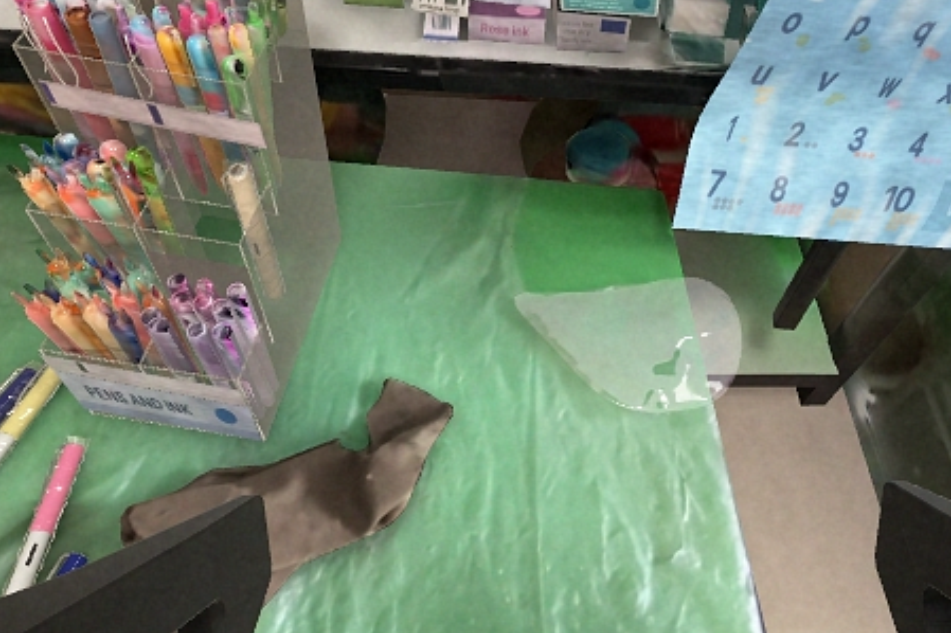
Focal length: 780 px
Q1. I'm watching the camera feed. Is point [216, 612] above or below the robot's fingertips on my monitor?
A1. below

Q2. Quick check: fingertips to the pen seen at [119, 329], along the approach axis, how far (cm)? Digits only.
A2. 33.1

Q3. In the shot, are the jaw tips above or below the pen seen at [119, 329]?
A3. below

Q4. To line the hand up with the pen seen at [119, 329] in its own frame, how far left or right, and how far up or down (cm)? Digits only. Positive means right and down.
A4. (-27.0, 11.6)

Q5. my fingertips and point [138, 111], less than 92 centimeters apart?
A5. yes

